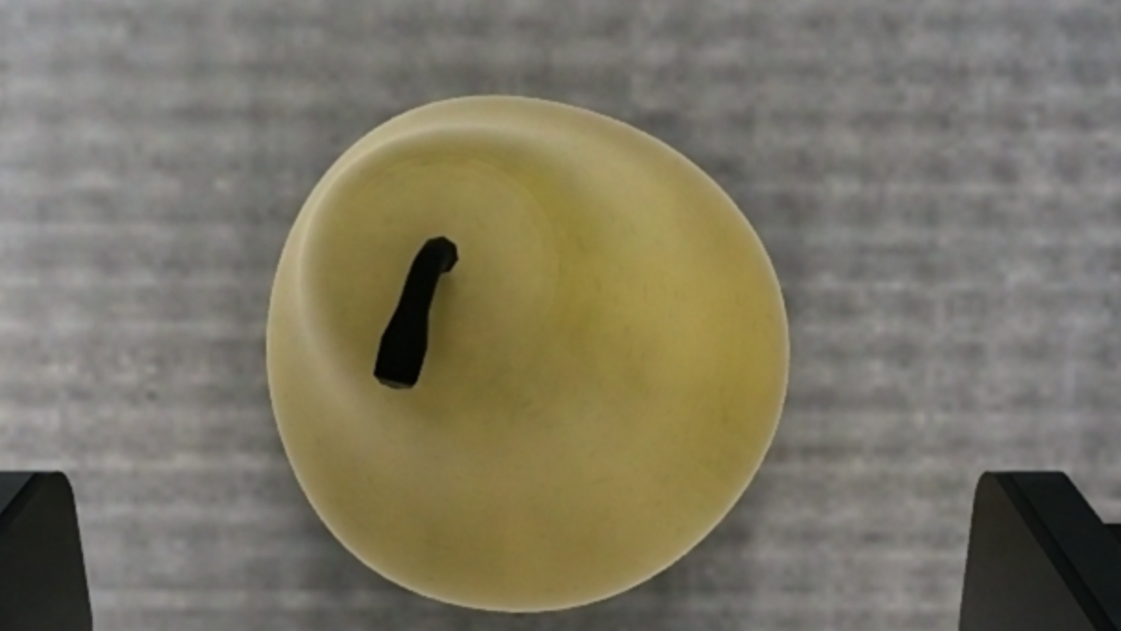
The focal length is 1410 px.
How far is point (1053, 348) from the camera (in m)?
0.242
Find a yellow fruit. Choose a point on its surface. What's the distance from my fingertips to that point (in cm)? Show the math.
Where the fingertips would meet: at (526, 531), depth ~ 14.1 cm
Yellow fruit: at (481, 420), depth ~ 15.4 cm
Ahead = object depth - fingertip depth = 15.4 - 14.1 = 1.3 cm
Right of the fingertips ~ -0.5 cm
Down from the fingertips ~ -1.1 cm
Straight-line distance = sqrt(ahead**2 + right**2 + down**2) = sqrt(1.3**2 + (-0.5)**2 + (-1.1)**2) = 1.8 cm
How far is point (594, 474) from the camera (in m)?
0.173
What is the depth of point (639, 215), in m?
0.168
